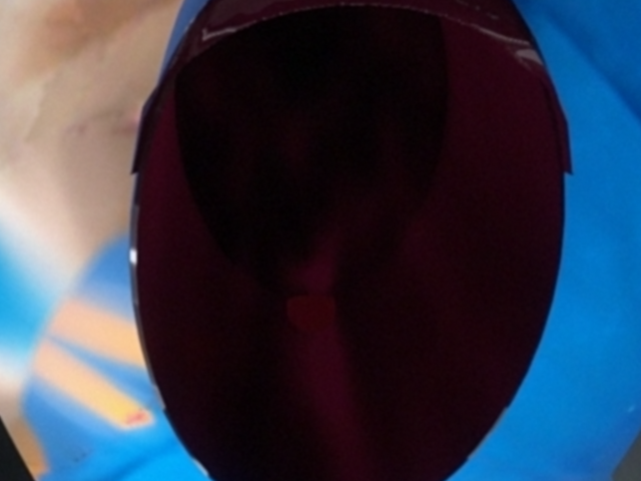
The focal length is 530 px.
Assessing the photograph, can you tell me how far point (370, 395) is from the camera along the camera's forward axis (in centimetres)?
16.6

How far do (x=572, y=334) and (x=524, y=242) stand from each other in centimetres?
21.9

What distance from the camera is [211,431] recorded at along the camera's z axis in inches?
4.65

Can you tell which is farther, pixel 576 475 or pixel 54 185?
pixel 576 475

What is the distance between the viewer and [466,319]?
136 mm

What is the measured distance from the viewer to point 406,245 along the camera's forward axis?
22.9 centimetres

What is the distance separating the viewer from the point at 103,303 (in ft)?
0.82

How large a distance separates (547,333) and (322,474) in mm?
193

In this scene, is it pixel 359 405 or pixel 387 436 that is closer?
pixel 387 436

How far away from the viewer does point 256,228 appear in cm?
22.8

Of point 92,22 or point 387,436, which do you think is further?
point 92,22

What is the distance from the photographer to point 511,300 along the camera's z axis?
0.11m

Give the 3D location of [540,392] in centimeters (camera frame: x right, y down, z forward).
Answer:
(14.1, 9.7, 30.6)

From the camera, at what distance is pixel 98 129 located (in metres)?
0.20

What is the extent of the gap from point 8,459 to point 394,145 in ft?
0.60

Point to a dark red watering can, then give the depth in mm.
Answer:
[323,368], 191 mm

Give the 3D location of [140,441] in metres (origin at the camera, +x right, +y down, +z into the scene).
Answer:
(-0.115, 0.131, 0.310)

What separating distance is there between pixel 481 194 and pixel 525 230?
4.4 cm
